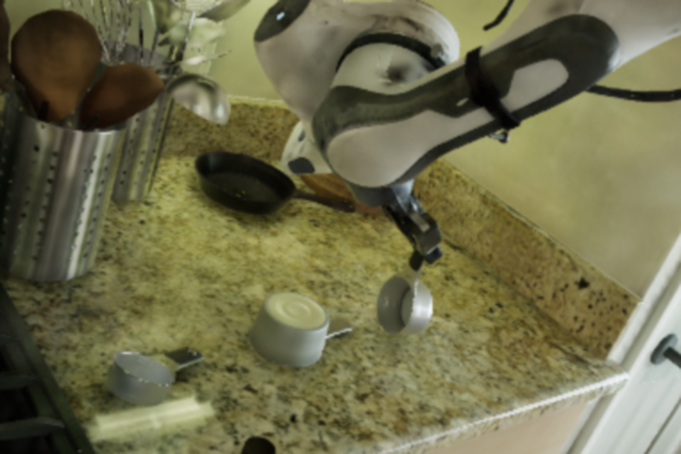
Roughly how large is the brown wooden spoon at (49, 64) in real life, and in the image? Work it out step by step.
True size ≈ 9.5 cm
Opposite edges: (25, 89), (91, 24)
Size in the image = √((91 − 25)² + (89 − 24)²) = 93 px
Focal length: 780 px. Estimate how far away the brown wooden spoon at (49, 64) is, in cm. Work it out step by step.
Distance = focal length × true size ÷ size in the image = 780 × 9.5 ÷ 93 = 79.7 cm
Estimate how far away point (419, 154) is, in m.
0.623
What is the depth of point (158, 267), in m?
0.936
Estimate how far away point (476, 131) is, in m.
0.598
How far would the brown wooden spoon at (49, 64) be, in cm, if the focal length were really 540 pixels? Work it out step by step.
Distance = focal length × true size ÷ size in the image = 540 × 9.5 ÷ 93 = 55.2 cm
